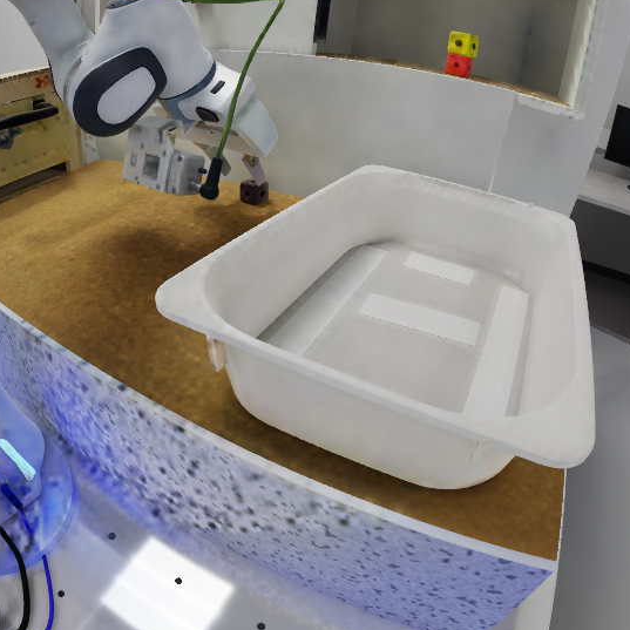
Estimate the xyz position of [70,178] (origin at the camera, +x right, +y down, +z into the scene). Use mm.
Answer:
(-529, -278, 805)

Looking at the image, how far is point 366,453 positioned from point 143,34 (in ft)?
1.49

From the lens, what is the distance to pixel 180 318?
26.9 cm

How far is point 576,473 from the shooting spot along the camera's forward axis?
1.628 feet

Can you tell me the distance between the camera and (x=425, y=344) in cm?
41.9

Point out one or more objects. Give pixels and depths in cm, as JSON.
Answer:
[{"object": "white plastic bin", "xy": [472, 373], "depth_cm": 38.5}]

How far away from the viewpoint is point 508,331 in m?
0.44

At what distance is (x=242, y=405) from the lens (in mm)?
351

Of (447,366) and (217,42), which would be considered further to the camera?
(217,42)

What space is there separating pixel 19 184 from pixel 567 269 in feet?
3.37

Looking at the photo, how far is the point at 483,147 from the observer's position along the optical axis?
552 mm

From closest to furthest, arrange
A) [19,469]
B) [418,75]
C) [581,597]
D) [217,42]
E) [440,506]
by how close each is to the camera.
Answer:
[440,506]
[581,597]
[19,469]
[418,75]
[217,42]

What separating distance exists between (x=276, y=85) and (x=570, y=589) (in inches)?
32.08

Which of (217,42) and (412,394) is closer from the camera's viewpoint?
(412,394)

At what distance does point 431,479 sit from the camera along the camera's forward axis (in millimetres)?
276

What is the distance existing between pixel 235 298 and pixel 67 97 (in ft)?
1.01

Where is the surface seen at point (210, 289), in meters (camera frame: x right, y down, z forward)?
(-0.078, -0.019, 0.320)

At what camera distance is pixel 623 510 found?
0.44 m
